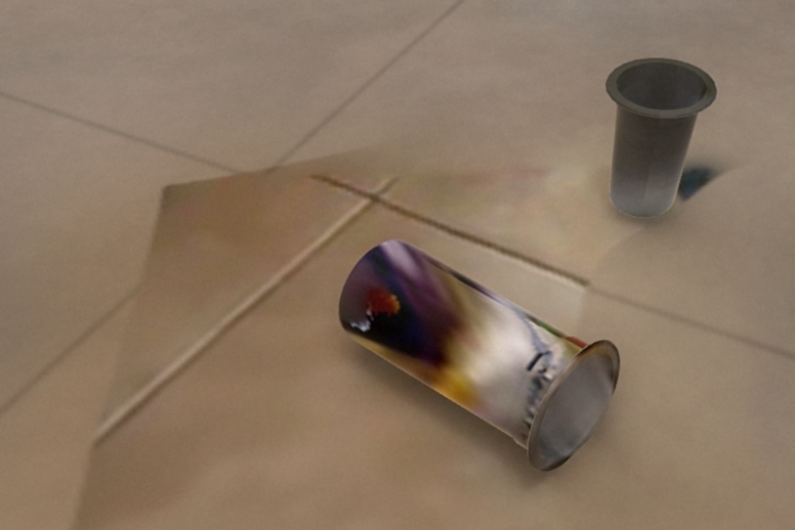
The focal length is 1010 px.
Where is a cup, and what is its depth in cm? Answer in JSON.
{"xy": [526, 364], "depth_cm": 29.0}
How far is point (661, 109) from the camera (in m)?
0.39
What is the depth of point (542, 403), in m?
0.28
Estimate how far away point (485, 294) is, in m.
0.31
